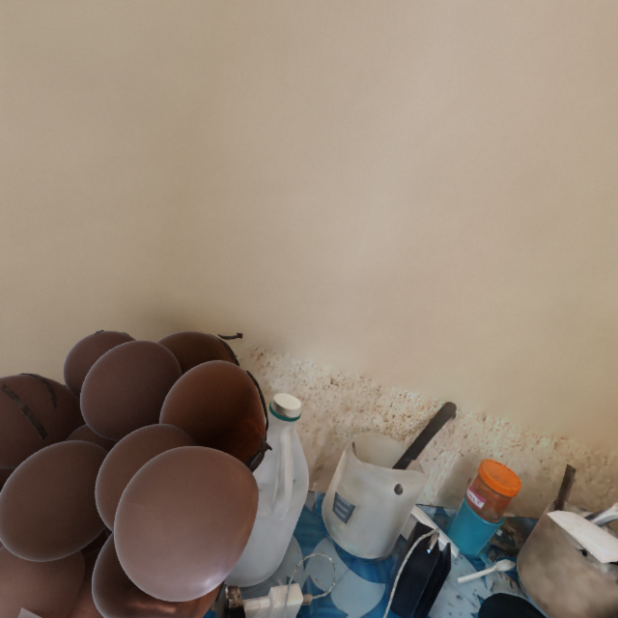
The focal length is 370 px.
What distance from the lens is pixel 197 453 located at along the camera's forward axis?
0.813 ft

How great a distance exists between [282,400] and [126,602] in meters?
0.274

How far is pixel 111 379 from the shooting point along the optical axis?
1.220ft

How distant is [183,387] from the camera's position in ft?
1.173

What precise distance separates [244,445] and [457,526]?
0.586 meters

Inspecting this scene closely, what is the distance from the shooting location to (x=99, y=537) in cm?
45.2

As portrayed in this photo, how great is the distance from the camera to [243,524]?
23.4 centimetres

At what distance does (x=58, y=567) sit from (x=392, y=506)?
439 mm

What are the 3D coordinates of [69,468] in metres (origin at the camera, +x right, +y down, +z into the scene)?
(-0.212, 0.141, 0.323)

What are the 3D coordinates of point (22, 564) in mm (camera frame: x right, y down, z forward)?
(-266, 237, 340)

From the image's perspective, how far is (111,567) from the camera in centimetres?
27.5

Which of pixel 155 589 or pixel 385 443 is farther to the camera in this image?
pixel 385 443

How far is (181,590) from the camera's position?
8.41 inches

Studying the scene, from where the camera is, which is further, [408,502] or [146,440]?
[408,502]

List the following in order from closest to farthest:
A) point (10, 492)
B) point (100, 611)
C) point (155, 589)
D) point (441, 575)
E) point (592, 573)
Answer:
point (155, 589)
point (100, 611)
point (10, 492)
point (441, 575)
point (592, 573)

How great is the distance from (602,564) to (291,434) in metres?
0.537

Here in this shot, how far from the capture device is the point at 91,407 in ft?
1.221
